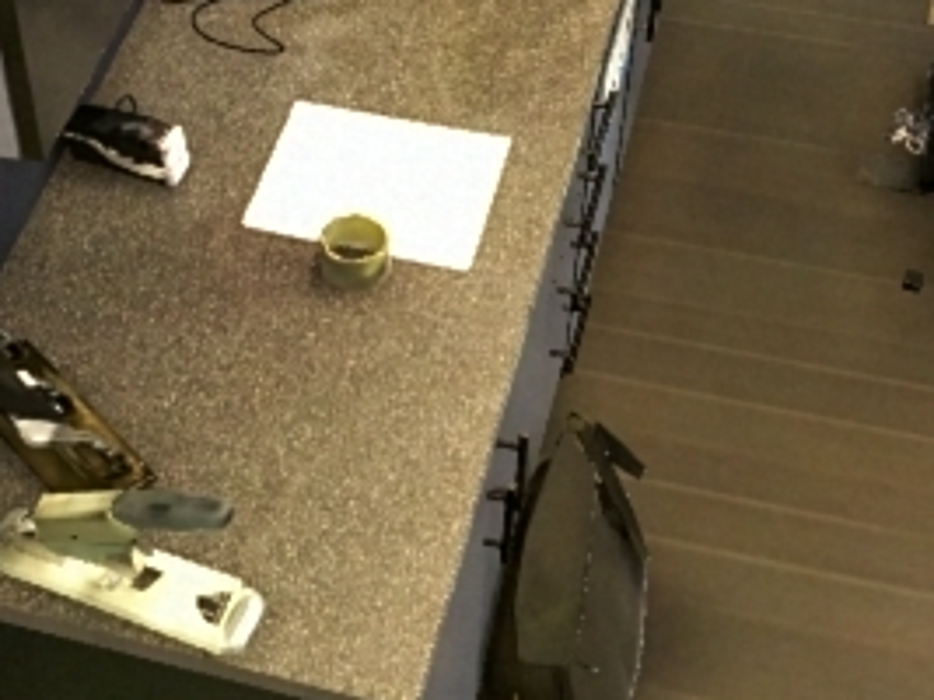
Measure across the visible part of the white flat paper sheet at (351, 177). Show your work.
Physical span ≈ 28.3 cm
Opposite edges: (269, 161), (489, 205)
Span in the image = √((489 - 269)² + (205 - 161)²) = 224 px
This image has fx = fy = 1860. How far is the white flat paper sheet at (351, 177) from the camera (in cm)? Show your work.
Distance = focal length · physical span / span in the image = 1860 · 28.3 / 224 = 235.0 cm
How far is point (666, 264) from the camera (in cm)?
334.1
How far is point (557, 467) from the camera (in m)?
2.723
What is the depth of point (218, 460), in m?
2.047
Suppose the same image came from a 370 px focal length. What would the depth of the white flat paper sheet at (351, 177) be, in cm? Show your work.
Distance = focal length · physical span / span in the image = 370 · 28.3 / 224 = 46.7 cm
